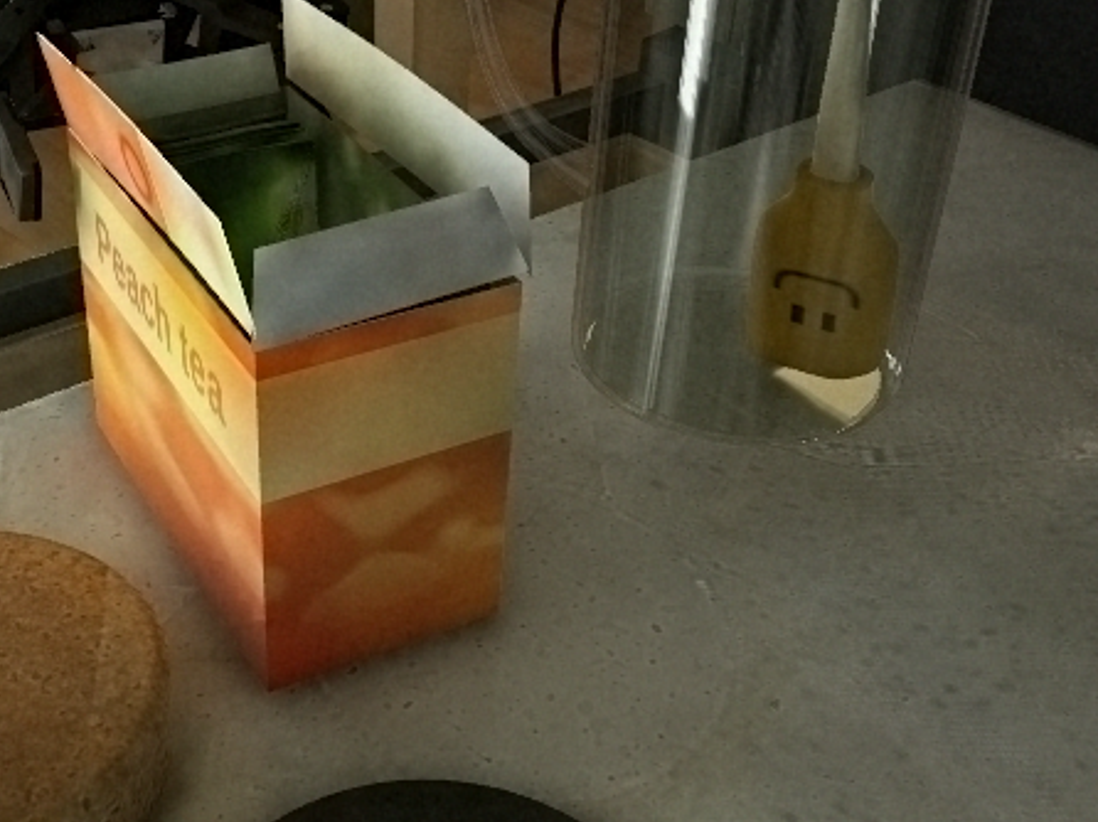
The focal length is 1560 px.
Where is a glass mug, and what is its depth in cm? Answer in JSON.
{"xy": [806, 239], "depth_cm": 45.5}
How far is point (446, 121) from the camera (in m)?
0.40
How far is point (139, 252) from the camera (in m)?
0.42
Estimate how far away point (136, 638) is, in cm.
38.4
